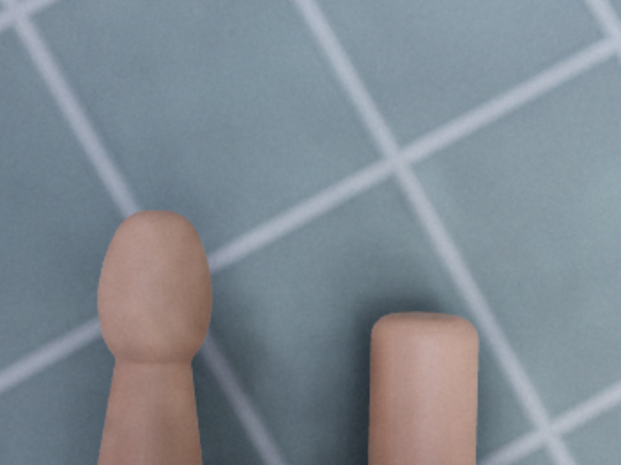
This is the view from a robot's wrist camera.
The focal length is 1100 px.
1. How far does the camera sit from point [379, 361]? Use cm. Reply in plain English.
The depth of point [379, 361] is 15.7cm.
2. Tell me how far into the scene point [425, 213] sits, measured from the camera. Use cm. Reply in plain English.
The distance between the lens and point [425, 213] is 17.0cm.
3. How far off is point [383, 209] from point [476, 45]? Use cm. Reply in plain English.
Taking depth into account, point [476, 45] and point [383, 209] are 2.9cm apart.
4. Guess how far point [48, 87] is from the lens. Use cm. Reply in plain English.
From the viewpoint of this photo, point [48, 87] is 16.3cm away.
